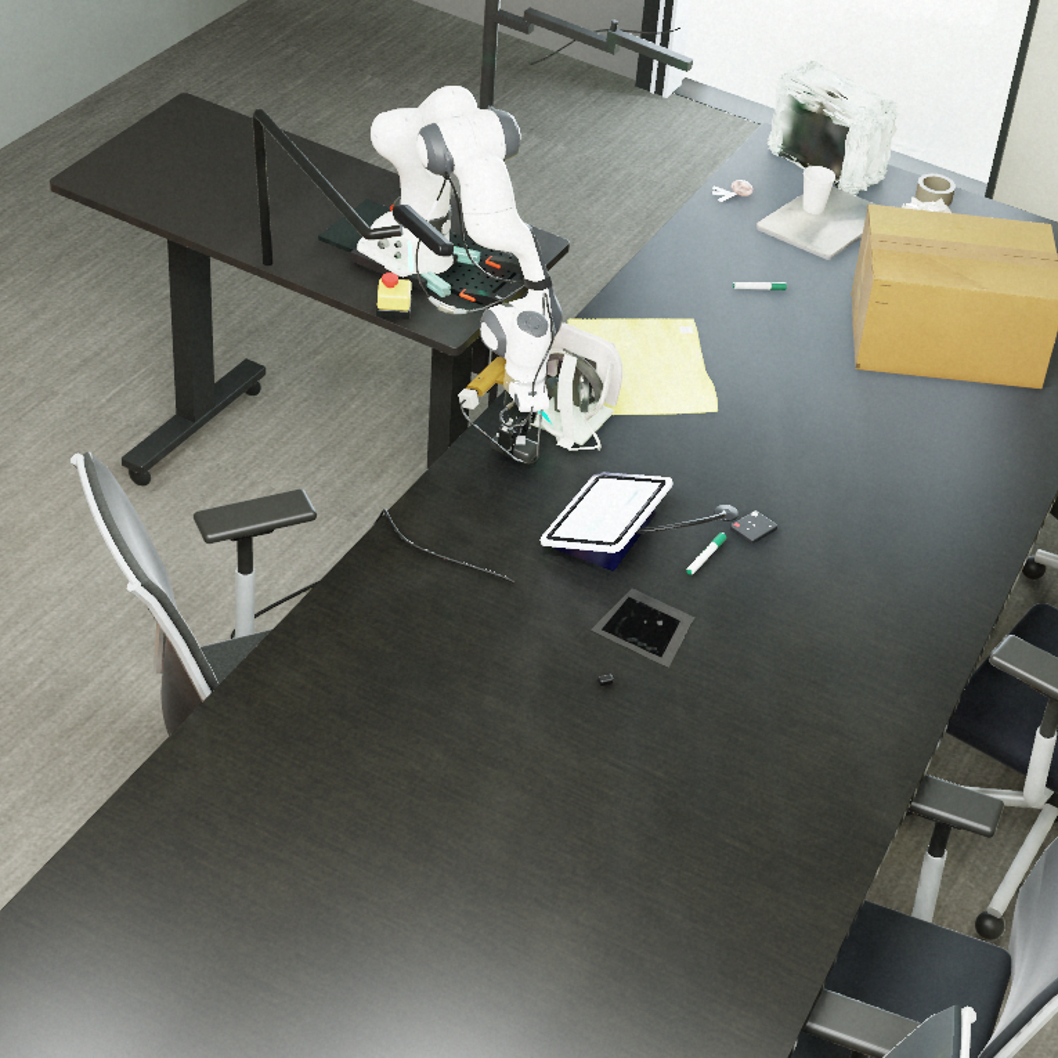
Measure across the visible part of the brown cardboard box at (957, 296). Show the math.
Actual size ≈ 41.4 cm
Opposite edges: (949, 378), (967, 214)
Size in the image = √((967 − 949)² + (378 − 214)²) = 165 px
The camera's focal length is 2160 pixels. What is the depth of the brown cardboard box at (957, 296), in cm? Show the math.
Distance from the camera = focal length × actual size / size in the image = 2160 × 41.4 / 165 = 542.0 cm
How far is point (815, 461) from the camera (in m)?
4.864
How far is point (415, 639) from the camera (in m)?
4.282
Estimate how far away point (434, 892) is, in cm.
380.2
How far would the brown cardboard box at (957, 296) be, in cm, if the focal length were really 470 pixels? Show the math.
Distance from the camera = focal length × actual size / size in the image = 470 × 41.4 / 165 = 117.9 cm
